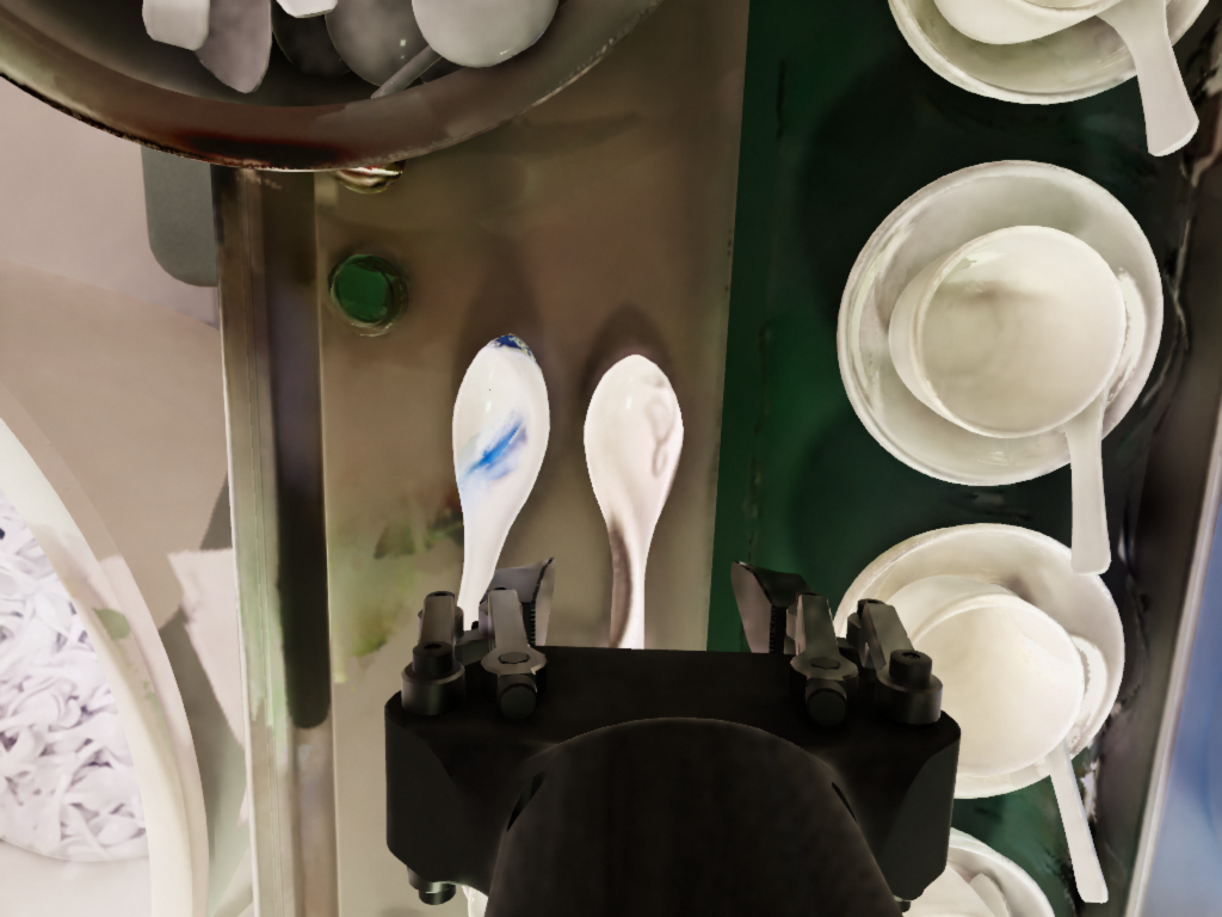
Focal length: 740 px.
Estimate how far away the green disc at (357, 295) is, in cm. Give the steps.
Physical size ≈ 3.0 cm
Opposite edges: (324, 295), (409, 295)
Apparent size = 409 − 324 = 85 px
Depth = focal length × physical size ÷ apparent size = 740 × 3.0 ÷ 85 = 26.1 cm
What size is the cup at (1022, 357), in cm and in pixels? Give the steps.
Physical size ≈ 7.1 cm
Opposite edges: (965, 243), (1056, 426)
Apparent size = √((1056 − 965)² + (426 − 243)²) = 204 px
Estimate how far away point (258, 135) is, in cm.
17.8
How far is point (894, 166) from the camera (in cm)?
30.3
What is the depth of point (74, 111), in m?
0.18
